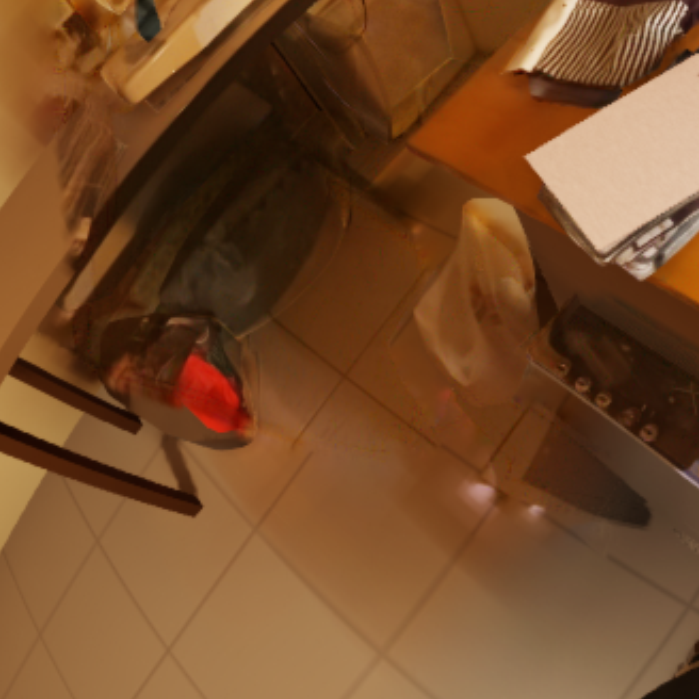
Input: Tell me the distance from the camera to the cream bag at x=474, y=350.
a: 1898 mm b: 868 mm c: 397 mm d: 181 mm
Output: b
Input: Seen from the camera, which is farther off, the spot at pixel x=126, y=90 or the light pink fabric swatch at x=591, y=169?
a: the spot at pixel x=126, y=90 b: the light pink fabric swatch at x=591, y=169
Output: a
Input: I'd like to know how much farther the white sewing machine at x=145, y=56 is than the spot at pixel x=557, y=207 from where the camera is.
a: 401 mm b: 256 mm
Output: a
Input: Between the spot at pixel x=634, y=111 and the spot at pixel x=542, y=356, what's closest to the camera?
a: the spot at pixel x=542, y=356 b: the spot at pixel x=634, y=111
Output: b
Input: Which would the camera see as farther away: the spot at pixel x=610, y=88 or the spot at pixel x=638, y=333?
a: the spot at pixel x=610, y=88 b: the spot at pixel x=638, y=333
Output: b
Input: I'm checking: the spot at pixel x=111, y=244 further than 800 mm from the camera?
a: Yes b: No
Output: a
